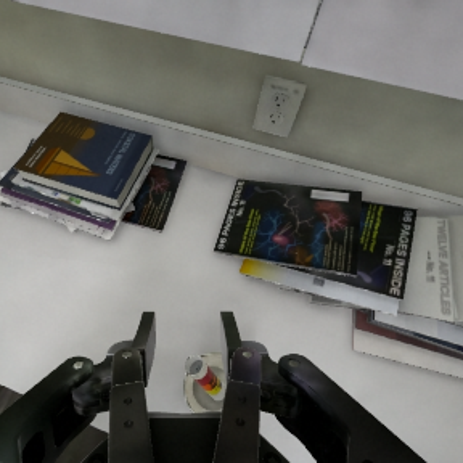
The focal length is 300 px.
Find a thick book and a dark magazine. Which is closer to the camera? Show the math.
Thick book: at (98, 153), depth ~ 65.9 cm
Dark magazine: at (306, 238), depth ~ 59.5 cm
Compare the depths: 59.5 < 65.9
Answer: dark magazine
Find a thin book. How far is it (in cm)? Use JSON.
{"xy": [44, 190], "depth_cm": 65.5}
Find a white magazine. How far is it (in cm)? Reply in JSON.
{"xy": [433, 232], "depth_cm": 56.0}
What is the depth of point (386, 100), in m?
0.482
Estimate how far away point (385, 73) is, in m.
0.159
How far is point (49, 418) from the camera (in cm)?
10.4
